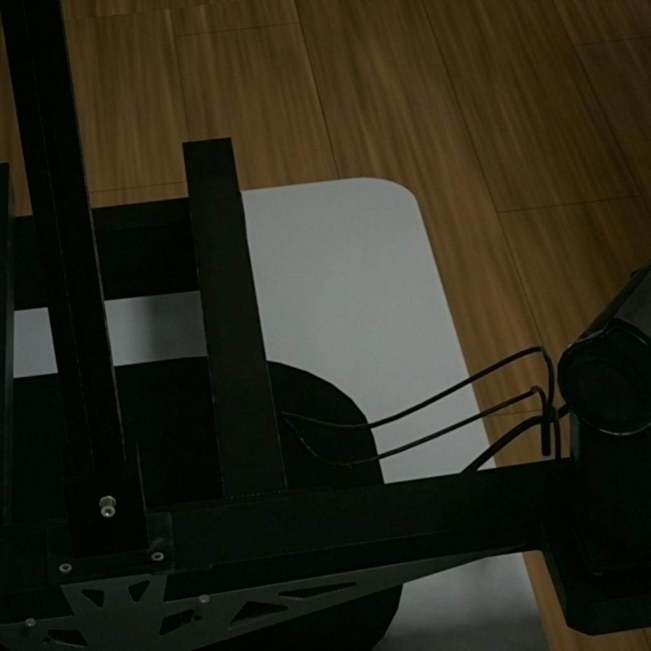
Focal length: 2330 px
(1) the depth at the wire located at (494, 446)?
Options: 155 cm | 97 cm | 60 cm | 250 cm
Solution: 155 cm
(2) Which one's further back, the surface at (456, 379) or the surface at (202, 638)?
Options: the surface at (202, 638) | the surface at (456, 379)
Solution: the surface at (456, 379)
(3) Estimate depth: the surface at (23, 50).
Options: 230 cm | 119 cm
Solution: 119 cm
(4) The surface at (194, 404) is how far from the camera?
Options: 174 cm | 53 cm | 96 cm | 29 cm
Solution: 174 cm
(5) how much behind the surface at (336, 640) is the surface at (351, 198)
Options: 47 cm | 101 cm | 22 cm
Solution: 47 cm
